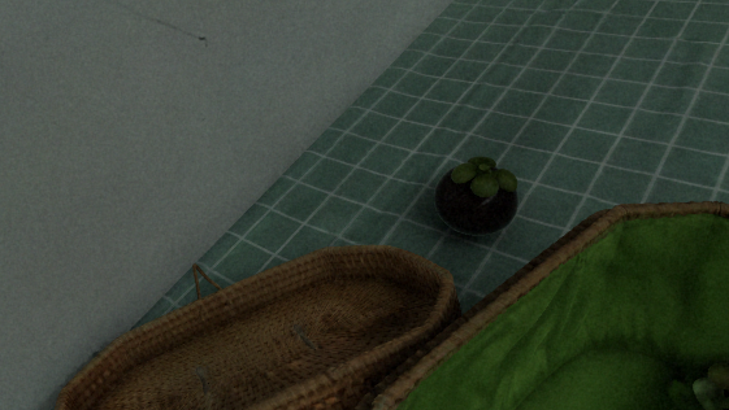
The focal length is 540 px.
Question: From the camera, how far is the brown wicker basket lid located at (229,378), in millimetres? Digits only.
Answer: 354

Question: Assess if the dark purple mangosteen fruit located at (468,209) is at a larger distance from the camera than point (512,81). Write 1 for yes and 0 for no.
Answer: 0

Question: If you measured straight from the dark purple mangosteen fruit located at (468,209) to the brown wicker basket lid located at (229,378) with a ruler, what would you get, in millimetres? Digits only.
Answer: 232

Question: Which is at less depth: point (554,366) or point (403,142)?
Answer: point (554,366)

